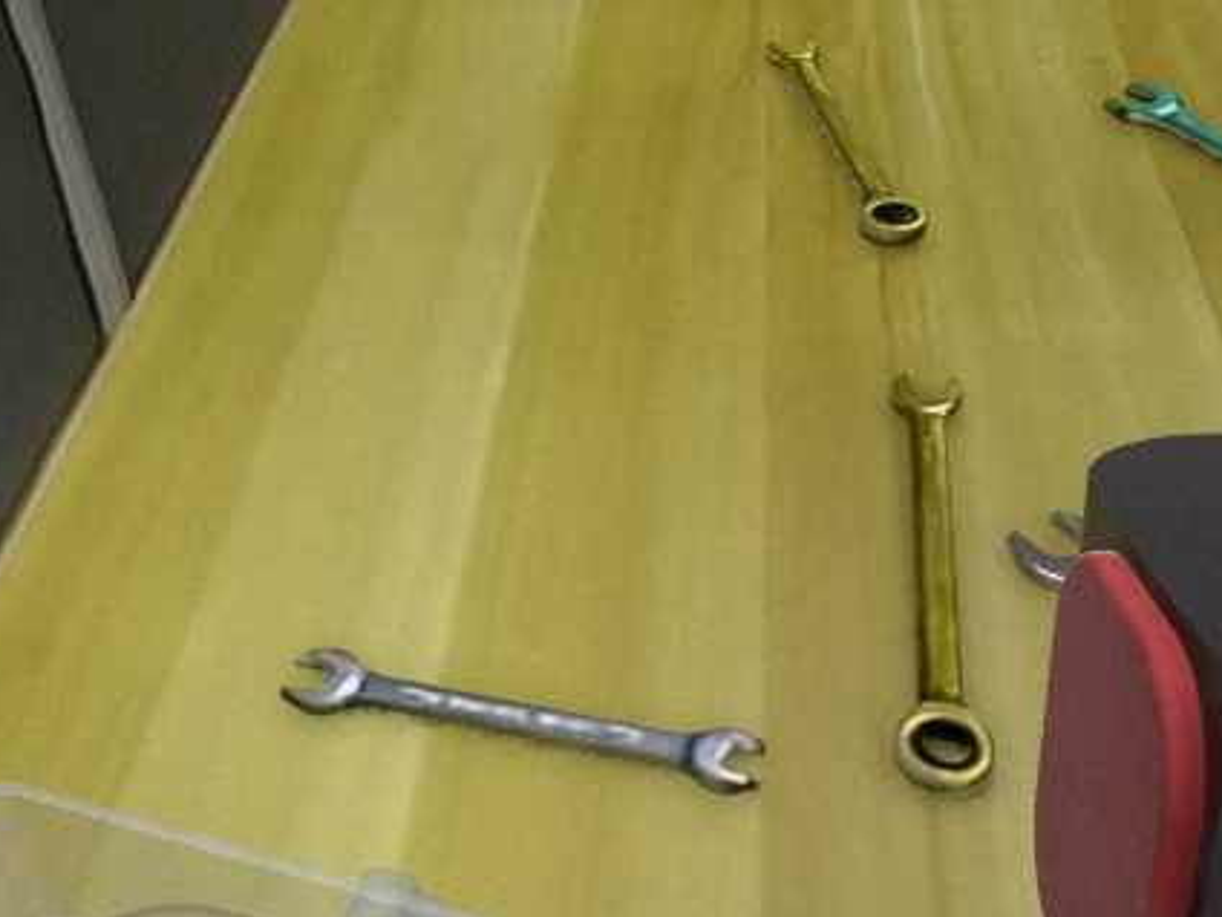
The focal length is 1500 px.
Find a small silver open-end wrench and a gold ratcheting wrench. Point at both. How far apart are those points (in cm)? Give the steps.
Small silver open-end wrench: at (598, 731), depth ≈ 36.4 cm
Gold ratcheting wrench: at (935, 722), depth ≈ 35.7 cm
Offset in the image plane ≈ 8.0 cm
Depth offset = 36.4 − 35.7 = 0.7 cm
Distance = √(offset in the image plane² + depth offset²) = √(8.0² + 0.7²) = 8.0 cm
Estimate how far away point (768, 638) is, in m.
0.390
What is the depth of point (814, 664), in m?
0.383
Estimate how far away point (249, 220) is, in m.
0.558
